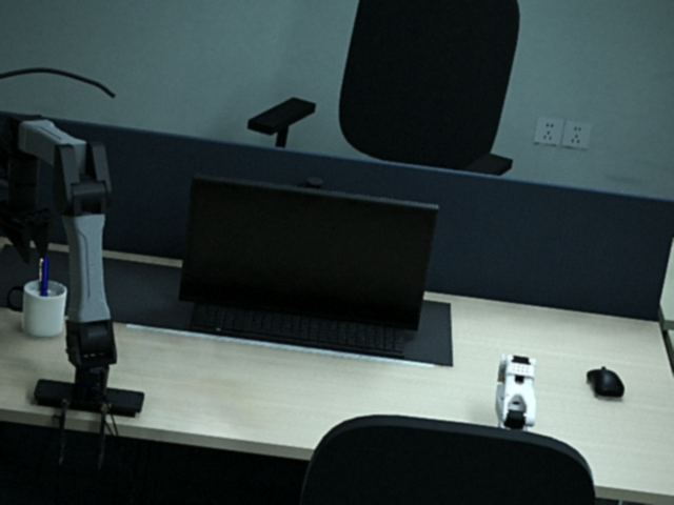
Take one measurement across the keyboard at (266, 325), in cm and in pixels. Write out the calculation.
Real size ~ 43.3 cm
Edge pixels: (191, 316), (404, 344)
Size in pixels = sqrt((404 - 191)**2 + (344 - 316)**2) = 215 px
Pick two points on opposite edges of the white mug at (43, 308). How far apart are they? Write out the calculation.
Real size ~ 11.6 cm
Edge pixels: (7, 306), (64, 310)
Size in pixels = sqrt((64 - 7)**2 + (310 - 306)**2) = 57 px
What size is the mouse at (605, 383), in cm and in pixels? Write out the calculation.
Real size ~ 5.8 cm
Edge pixels: (594, 390), (618, 376)
Size in pixels = sqrt((618 - 594)**2 + (390 - 376)**2) = 28 px
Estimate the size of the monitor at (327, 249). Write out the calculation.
Real size ~ 49.3 cm
Edge pixels: (186, 231), (429, 262)
Size in pixels = sqrt((429 - 186)**2 + (262 - 231)**2) = 245 px
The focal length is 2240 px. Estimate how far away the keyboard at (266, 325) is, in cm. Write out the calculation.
Depth = focal length * real size / size in pixels = 2240 * 43.3 / 215 = 451.1 cm
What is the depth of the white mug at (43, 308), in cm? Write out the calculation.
Depth = focal length * real size / size in pixels = 2240 * 11.6 / 57 = 455.9 cm
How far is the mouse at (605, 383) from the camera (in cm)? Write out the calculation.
Depth = focal length * real size / size in pixels = 2240 * 5.8 / 28 = 464.0 cm
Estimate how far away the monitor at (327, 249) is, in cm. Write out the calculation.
Depth = focal length * real size / size in pixels = 2240 * 49.3 / 245 = 450.7 cm
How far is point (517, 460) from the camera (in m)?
3.417
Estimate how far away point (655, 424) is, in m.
4.375
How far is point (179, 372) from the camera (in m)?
4.308
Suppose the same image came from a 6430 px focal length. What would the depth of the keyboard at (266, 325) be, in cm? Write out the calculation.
Depth = focal length * real size / size in pixels = 6430 * 43.3 / 215 = 1295.0 cm
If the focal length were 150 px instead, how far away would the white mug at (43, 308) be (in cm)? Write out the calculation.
Depth = focal length * real size / size in pixels = 150 * 11.6 / 57 = 30.5 cm
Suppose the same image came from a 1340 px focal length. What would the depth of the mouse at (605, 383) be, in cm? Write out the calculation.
Depth = focal length * real size / size in pixels = 1340 * 5.8 / 28 = 277.6 cm
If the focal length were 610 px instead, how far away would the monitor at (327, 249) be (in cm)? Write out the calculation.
Depth = focal length * real size / size in pixels = 610 * 49.3 / 245 = 122.7 cm
